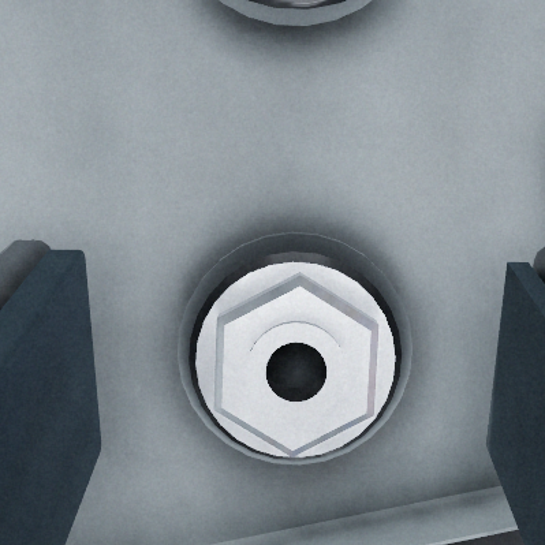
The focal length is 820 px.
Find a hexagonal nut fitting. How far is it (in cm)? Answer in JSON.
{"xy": [353, 402], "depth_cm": 9.5}
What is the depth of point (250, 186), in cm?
10.6
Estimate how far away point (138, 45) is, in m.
0.103
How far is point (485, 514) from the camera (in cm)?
10.8
